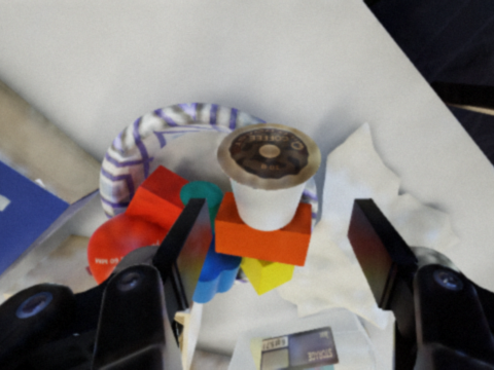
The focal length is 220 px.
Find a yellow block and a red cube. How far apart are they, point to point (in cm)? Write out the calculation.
Yellow block: at (274, 273), depth ~ 15.2 cm
Red cube: at (161, 194), depth ~ 14.0 cm
Gap across the image ~ 8.9 cm
Depth gap = 15.2 - 14.0 = 1.2 cm
Total distance = sqrt(gap across the image**2 + depth gap**2) = sqrt(8.9**2 + 1.2**2) = 9.0 cm
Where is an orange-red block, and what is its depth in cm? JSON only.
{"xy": [234, 230], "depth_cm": 13.7}
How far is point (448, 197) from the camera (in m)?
0.200
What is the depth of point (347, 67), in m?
0.150
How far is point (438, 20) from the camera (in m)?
0.753
